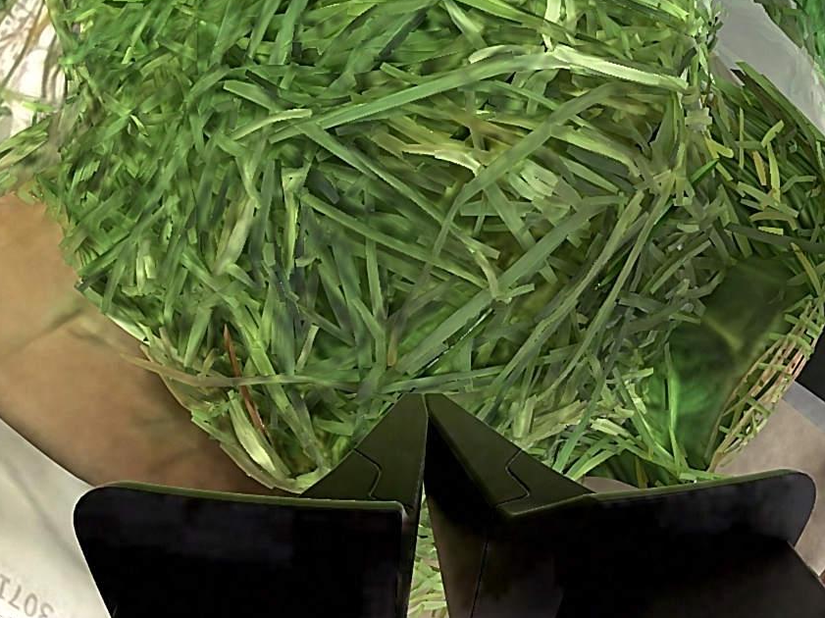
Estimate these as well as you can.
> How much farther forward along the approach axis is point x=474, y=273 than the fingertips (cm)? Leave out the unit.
10.8
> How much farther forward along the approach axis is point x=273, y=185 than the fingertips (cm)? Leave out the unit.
11.8
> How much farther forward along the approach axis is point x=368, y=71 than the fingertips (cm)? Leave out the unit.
12.9
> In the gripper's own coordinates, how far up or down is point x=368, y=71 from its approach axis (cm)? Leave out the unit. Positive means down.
-9.2
